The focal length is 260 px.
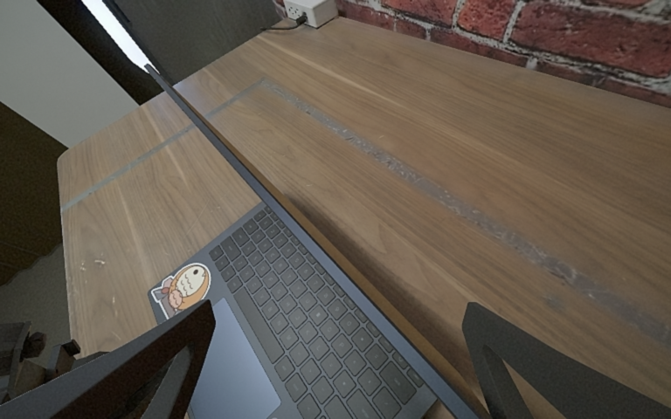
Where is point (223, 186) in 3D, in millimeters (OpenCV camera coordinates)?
(-181, -37, 426)

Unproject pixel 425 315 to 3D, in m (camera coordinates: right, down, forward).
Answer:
(0.089, 0.104, 0.260)

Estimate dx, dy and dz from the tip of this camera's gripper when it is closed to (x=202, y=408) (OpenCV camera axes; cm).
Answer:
(-12.8, 14.9, 14.6)

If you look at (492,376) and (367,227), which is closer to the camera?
(492,376)

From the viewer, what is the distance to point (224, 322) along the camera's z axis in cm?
29.1

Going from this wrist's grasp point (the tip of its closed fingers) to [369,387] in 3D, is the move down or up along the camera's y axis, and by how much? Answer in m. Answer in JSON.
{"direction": "down", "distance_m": 0.113}

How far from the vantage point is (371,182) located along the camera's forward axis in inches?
14.27

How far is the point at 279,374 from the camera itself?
25.1 centimetres

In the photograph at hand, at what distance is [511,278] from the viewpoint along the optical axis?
26.0 cm

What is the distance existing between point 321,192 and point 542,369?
1.054ft

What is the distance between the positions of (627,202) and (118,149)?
0.826 metres

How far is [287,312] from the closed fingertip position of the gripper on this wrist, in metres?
0.195

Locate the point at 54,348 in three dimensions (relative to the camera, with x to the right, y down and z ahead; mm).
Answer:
(-256, 127, 241)

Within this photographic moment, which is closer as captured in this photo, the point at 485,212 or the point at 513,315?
the point at 513,315

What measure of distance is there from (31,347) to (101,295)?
0.694 feet

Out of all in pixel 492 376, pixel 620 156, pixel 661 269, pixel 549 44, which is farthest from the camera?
pixel 549 44

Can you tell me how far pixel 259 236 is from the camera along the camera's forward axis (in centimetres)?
34.1

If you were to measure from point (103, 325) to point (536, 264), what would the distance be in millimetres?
511

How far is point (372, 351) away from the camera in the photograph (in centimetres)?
24.3

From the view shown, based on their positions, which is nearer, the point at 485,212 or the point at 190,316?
the point at 190,316

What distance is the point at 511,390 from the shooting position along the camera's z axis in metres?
0.084

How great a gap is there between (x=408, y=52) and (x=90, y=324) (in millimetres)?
664

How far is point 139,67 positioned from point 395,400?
1.954 meters

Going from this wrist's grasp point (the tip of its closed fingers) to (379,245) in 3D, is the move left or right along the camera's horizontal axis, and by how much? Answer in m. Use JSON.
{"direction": "right", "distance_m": 0.051}

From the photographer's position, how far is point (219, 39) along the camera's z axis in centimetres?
158.5

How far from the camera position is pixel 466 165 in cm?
34.2

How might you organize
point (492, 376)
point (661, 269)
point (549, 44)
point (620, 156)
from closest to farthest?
point (492, 376) < point (661, 269) < point (620, 156) < point (549, 44)
